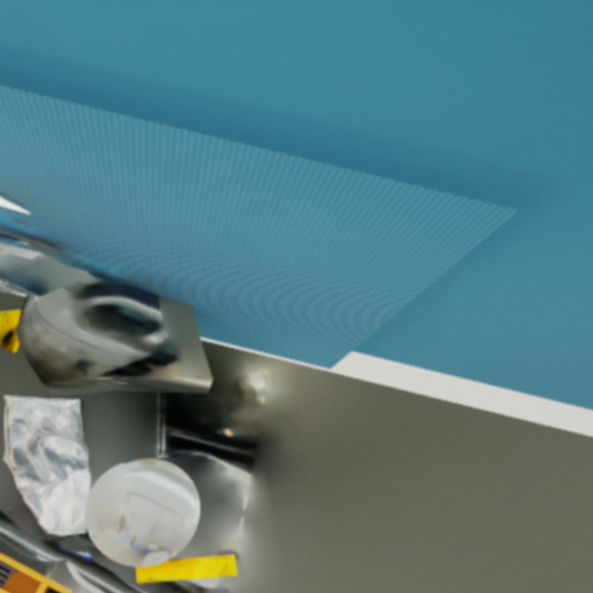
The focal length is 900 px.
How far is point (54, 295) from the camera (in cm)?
102.9
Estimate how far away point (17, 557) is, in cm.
109.8
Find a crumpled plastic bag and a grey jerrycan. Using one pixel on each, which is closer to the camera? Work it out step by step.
Crumpled plastic bag: at (48, 453), depth: about 117.2 cm
Grey jerrycan: at (127, 326), depth: about 105.6 cm
Depths: 105.6 < 117.2
Closer: grey jerrycan
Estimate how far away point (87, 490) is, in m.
1.176
